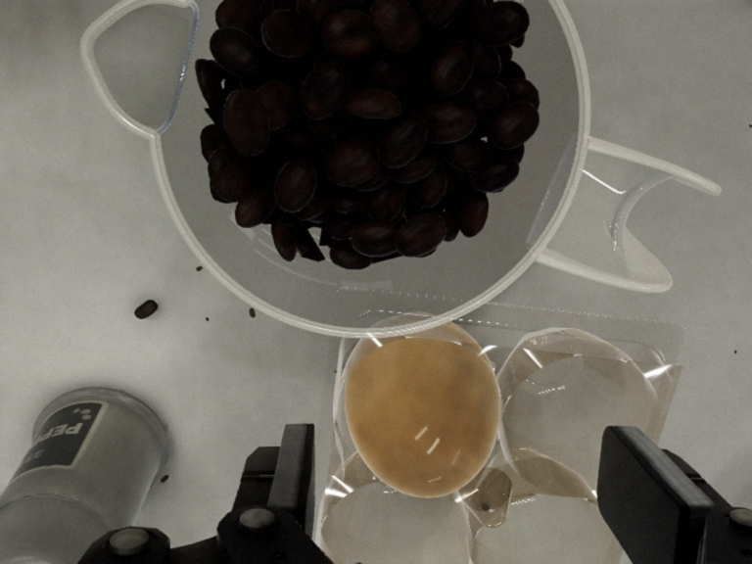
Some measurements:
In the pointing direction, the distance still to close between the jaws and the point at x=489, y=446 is 1 in.
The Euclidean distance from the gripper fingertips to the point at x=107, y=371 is 5 in.
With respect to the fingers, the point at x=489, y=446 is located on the right.
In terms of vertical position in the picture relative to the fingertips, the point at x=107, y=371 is further up.
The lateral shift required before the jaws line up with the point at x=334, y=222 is 1 in to the left.
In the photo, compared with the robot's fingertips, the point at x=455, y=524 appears lower.
